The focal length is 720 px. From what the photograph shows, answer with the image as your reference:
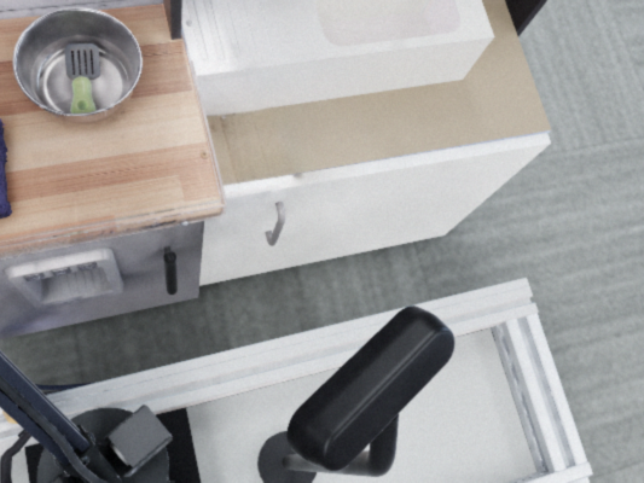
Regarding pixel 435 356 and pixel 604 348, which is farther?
pixel 604 348

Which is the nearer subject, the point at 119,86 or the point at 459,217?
the point at 119,86

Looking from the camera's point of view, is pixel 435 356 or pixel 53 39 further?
pixel 53 39

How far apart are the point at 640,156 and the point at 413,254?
0.558 meters

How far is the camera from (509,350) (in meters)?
0.779

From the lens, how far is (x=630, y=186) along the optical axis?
145.0cm

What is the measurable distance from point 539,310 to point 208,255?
2.152 ft

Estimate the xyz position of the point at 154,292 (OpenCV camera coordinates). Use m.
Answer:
(-0.252, 0.077, 1.080)

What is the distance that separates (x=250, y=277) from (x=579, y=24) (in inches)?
36.18

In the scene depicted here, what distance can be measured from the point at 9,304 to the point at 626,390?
1.063m

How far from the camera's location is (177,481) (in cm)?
64.1

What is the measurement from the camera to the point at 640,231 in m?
1.424

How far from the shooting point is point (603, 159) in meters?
1.456

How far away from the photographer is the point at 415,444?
742mm

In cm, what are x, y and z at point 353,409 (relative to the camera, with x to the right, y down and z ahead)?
(1.4, 7.4, 31.4)

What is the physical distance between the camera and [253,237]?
997mm

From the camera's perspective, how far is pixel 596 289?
1.367m
